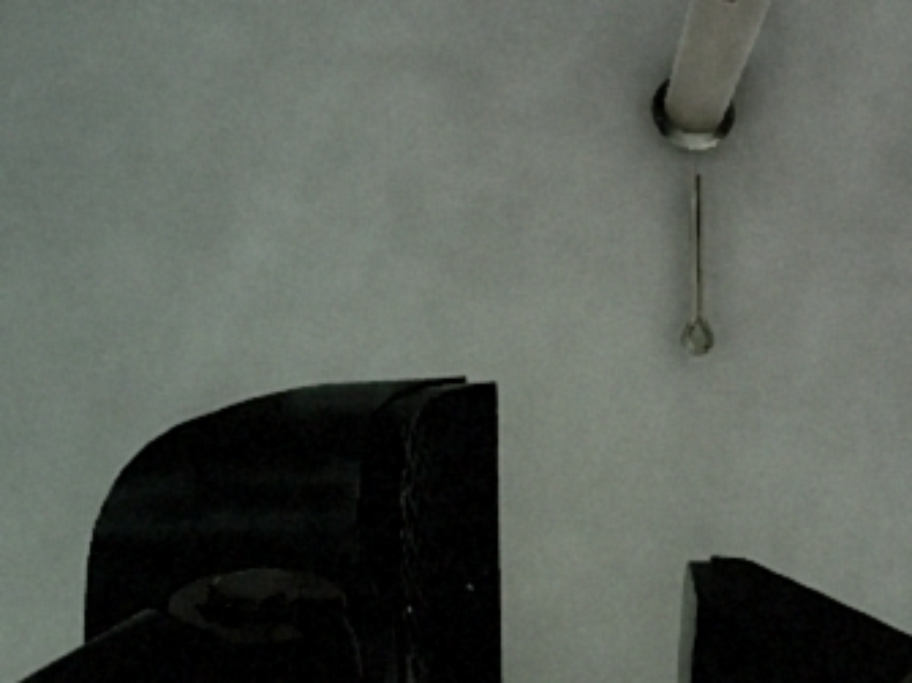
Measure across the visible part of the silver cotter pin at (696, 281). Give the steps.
Physical span ≈ 4.2 cm
Edges: (696, 166), (696, 356)
Apparent span = 356 − 166 = 190 px
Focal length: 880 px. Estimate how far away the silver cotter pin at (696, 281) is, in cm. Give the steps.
Distance = focal length × physical span ÷ apparent span = 880 × 4.2 ÷ 190 = 19.5 cm
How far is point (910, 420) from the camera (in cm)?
17.7
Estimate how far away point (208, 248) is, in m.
0.189
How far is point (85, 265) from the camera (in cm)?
18.8
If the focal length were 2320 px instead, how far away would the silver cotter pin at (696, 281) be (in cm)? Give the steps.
Distance = focal length × physical span ÷ apparent span = 2320 × 4.2 ÷ 190 = 51.3 cm
